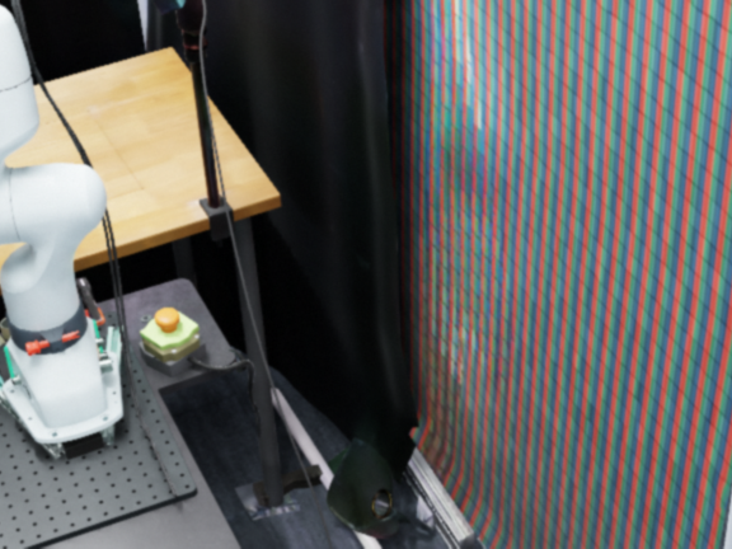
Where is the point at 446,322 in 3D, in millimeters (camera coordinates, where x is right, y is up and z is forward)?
(155, -92, 3036)

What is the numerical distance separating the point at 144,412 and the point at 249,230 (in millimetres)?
600

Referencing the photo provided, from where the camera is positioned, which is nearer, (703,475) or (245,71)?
(703,475)

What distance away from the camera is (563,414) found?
265.5cm

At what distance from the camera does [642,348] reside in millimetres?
2336

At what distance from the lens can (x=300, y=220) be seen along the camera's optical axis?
325.0cm

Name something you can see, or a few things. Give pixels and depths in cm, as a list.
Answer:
- stop button (159, 341): 253.7 cm

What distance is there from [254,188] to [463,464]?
2.332ft

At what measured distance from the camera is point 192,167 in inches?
117.54

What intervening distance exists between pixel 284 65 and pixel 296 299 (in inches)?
24.26

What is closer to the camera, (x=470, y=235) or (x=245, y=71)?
(x=470, y=235)

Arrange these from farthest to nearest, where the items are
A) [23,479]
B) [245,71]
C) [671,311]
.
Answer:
[245,71] > [23,479] > [671,311]

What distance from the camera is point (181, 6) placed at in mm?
2512

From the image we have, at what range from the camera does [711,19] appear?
1.910 metres

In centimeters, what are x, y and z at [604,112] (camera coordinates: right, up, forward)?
(33.6, 22.8, 223.1)

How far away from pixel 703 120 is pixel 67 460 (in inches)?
42.68

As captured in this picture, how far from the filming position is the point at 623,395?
7.988 feet

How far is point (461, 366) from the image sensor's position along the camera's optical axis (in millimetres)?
3026
